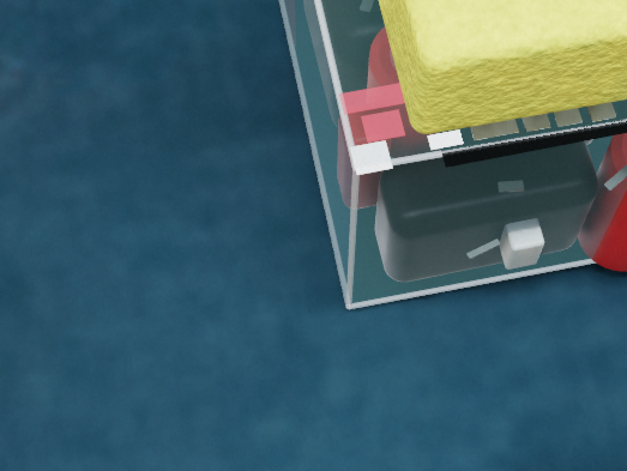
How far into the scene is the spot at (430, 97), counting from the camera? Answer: 22.8 cm
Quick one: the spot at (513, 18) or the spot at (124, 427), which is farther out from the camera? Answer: the spot at (124, 427)
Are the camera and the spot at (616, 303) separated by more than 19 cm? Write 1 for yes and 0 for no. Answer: 1
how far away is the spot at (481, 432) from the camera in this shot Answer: 32.0 cm
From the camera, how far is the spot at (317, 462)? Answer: 31.8 cm
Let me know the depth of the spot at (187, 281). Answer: 33.5 cm
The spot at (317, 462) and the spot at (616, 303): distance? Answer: 8.3 cm
